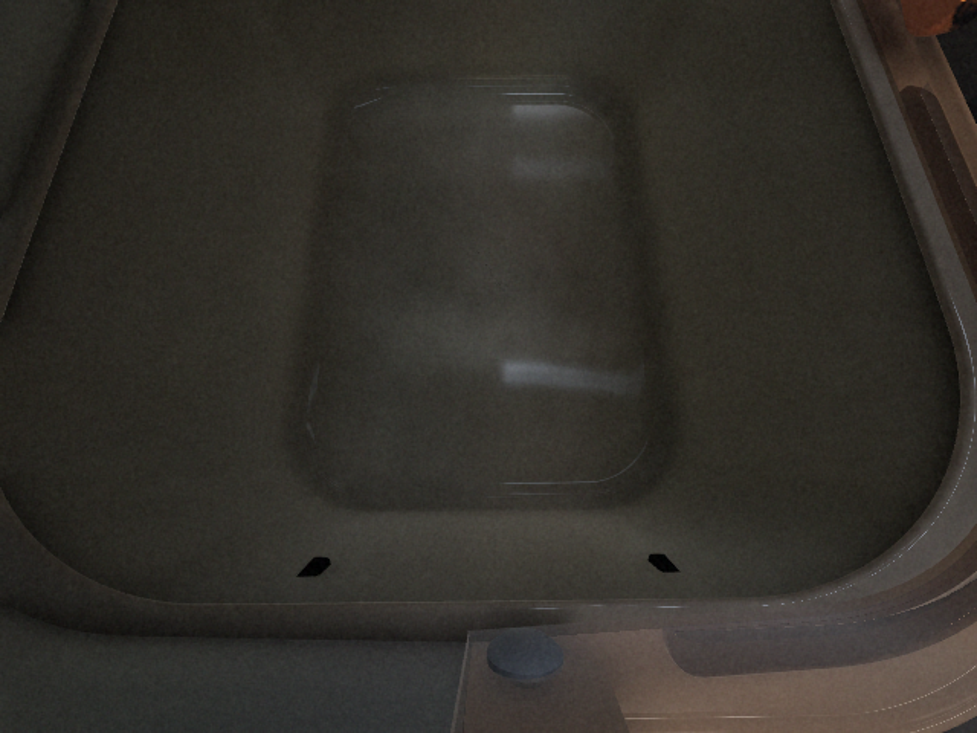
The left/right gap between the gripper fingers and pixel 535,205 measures 3 cm right.
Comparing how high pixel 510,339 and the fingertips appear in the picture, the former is higher.
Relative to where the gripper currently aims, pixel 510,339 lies 1 cm right and 4 cm up.
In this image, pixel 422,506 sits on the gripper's left.
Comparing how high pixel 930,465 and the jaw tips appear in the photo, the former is higher.
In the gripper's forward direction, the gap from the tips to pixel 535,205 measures 19 cm.
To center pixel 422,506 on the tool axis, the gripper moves 4 cm left and 4 cm down.
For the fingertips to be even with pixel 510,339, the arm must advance 13 cm.
